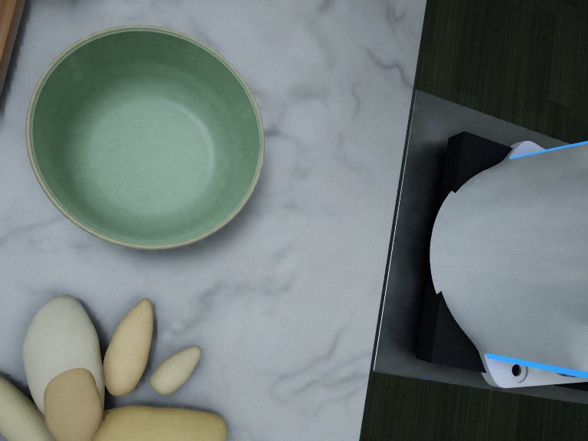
Taking point (195, 86) as the reference, point (436, 210) is farther away by 86 millimetres.
From point (189, 360) to the green bowl located at (140, 97) it is 159 millimetres.
Seen from the camera, the green bowl located at (140, 97) lies at a depth of 287 millimetres.
The distance of point (264, 396) from point (212, 276) is about 82 millimetres.
Between point (280, 170) and point (189, 360), the lens is nearest to point (189, 360).
From the lens, point (304, 60) is about 333 millimetres away.
